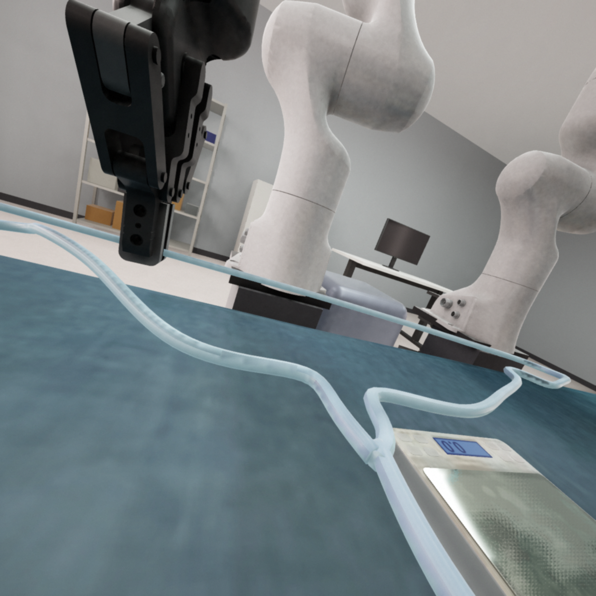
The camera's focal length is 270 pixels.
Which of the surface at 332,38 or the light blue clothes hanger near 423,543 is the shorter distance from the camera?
the light blue clothes hanger near 423,543

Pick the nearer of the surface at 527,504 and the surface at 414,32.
the surface at 527,504

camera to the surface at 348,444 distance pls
16.5 cm

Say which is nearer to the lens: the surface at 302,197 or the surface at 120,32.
the surface at 120,32

